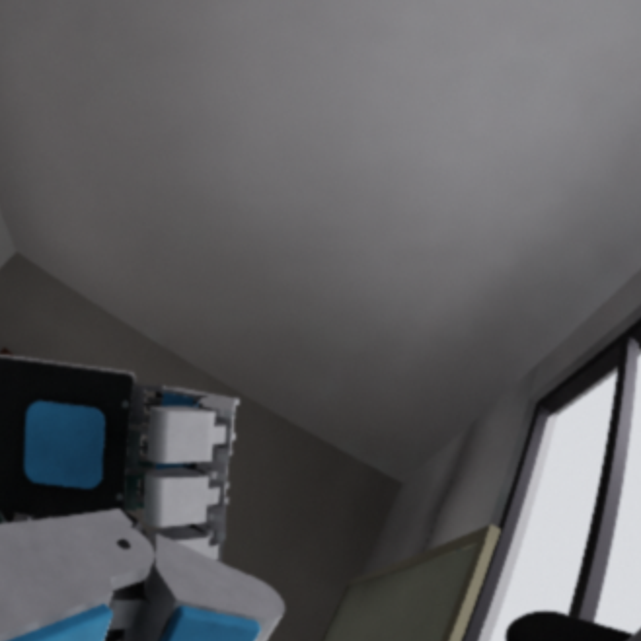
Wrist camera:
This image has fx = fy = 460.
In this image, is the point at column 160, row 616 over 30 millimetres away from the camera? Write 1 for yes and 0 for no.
1
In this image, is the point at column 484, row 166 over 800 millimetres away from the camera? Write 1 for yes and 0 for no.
1
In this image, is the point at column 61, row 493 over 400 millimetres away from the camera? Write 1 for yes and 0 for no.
0
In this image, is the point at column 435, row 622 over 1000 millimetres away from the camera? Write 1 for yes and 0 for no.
0
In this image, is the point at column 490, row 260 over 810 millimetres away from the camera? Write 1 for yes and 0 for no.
1
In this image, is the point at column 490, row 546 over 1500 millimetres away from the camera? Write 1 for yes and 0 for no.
0
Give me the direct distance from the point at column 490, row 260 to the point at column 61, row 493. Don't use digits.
One thousand five hundred eighty-five millimetres.
